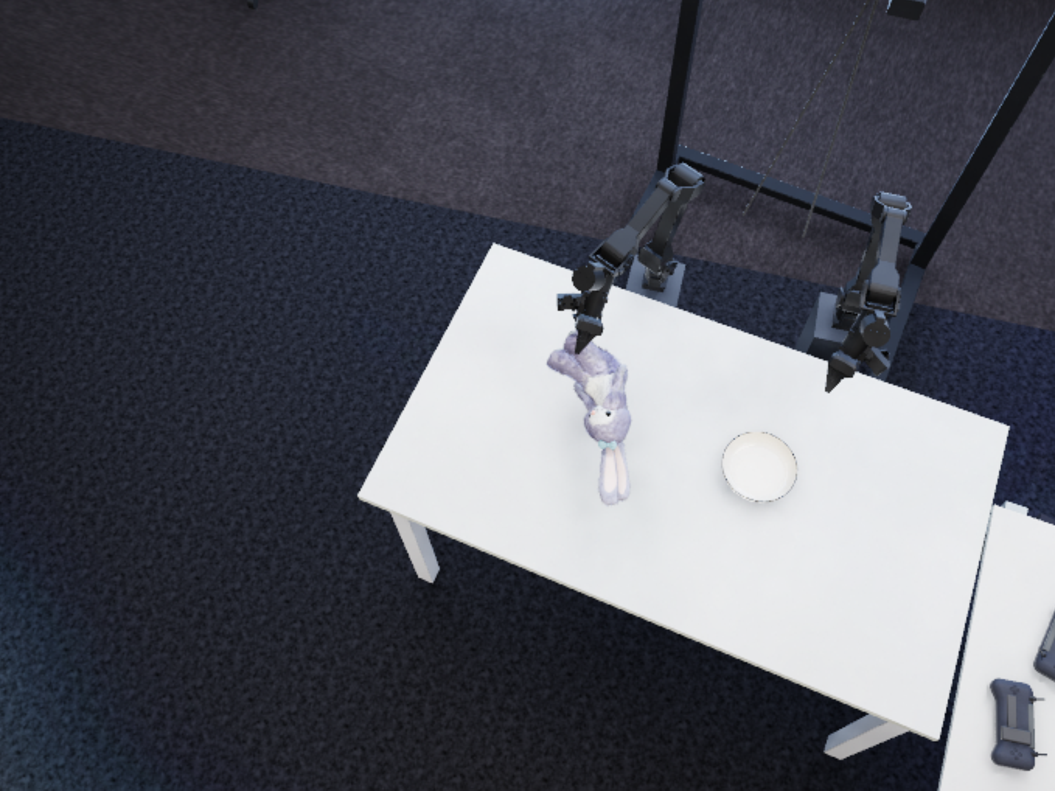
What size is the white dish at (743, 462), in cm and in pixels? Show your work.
Physical size ≈ 17.5 cm
Edges: (722, 467), (796, 467)
Apparent size = 796 − 722 = 74 px
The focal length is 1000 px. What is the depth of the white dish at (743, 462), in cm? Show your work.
Distance from the camera = focal length × physical size ÷ apparent size = 1000 × 17.5 ÷ 74 = 236.5 cm
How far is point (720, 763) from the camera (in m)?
2.790
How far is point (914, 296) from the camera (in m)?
3.353
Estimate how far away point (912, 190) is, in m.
3.718
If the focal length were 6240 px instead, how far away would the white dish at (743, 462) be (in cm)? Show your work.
Distance from the camera = focal length × physical size ÷ apparent size = 6240 × 17.5 ÷ 74 = 1475.7 cm
